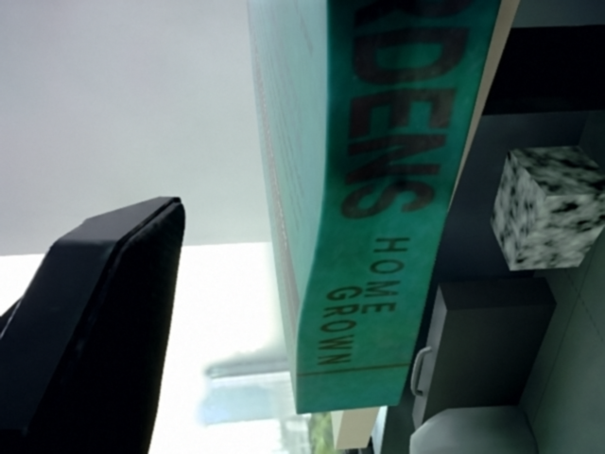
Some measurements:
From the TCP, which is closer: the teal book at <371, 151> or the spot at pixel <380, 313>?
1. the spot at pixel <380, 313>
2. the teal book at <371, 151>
2
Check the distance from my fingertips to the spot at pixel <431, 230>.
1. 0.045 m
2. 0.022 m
1
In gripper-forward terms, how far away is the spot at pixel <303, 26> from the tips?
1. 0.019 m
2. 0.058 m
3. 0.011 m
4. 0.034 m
4
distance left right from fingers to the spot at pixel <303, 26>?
0.017 m to the left
